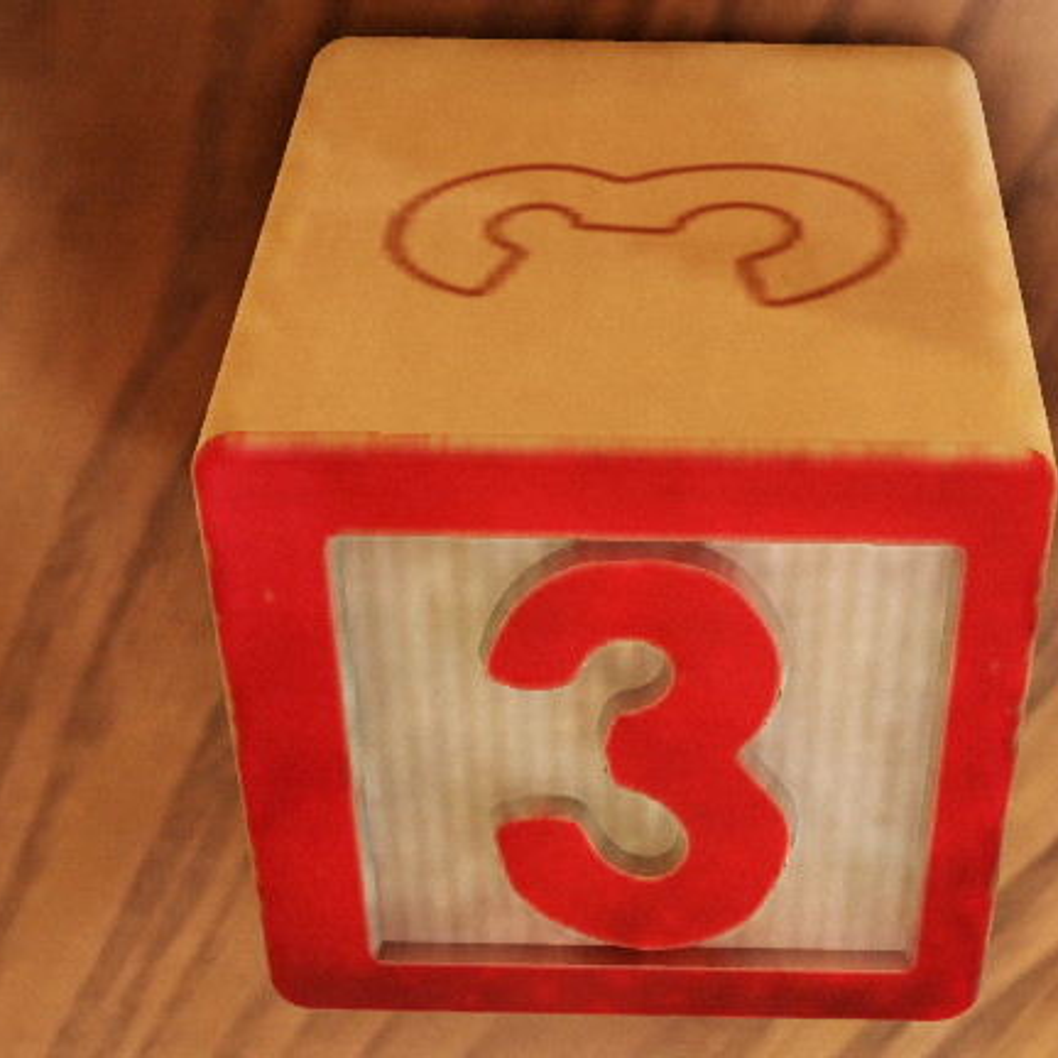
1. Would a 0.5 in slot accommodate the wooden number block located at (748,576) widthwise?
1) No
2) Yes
1
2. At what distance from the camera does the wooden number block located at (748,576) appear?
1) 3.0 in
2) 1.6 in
1
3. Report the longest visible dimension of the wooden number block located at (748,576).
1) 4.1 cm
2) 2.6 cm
1
